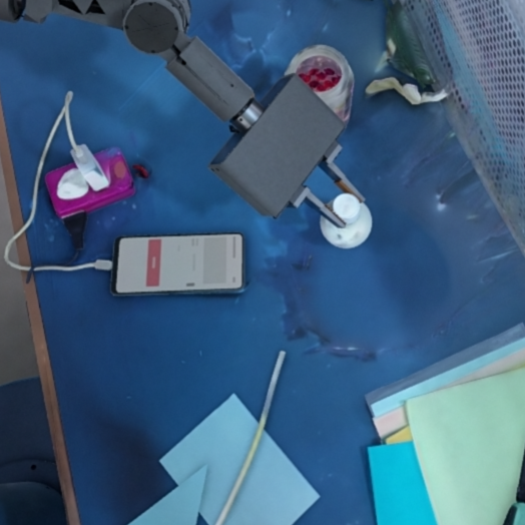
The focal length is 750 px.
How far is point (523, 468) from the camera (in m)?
0.834
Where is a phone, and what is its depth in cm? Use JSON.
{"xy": [185, 269], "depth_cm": 92.2}
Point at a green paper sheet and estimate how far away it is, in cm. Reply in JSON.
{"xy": [483, 433], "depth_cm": 85.1}
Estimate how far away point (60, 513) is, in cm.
117.4
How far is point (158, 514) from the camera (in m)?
0.812
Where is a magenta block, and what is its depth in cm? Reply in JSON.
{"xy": [113, 163], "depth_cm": 94.7}
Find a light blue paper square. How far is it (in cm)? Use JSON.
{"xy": [213, 437], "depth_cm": 84.8}
